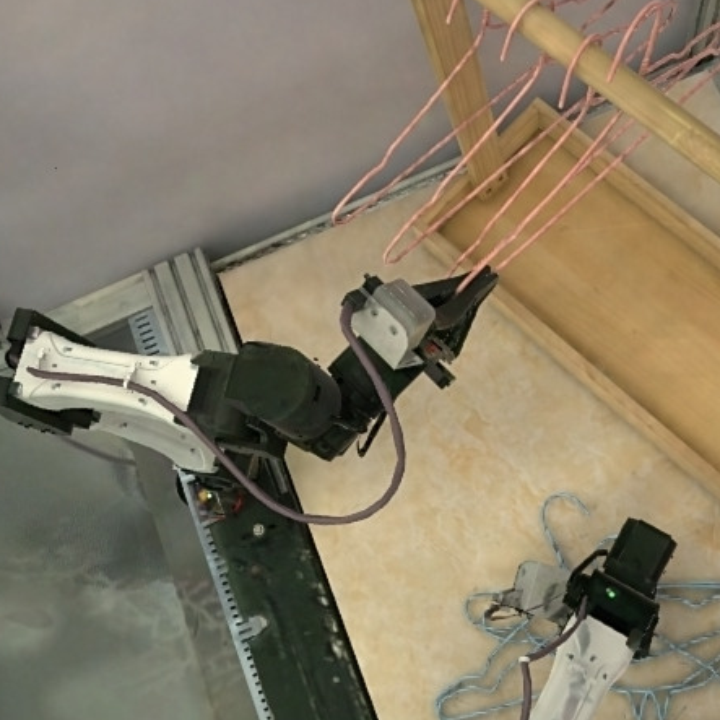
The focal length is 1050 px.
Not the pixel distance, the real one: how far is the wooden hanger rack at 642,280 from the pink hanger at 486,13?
about 1.7 ft
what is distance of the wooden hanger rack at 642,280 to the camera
about 4.4 ft
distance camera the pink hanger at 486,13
about 3.0 ft
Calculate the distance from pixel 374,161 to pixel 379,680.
about 2.2 ft
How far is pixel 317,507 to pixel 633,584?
about 1.5 ft
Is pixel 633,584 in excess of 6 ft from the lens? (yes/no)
no
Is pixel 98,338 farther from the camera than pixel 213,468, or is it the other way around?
pixel 98,338
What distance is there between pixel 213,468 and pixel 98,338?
about 1.3 ft
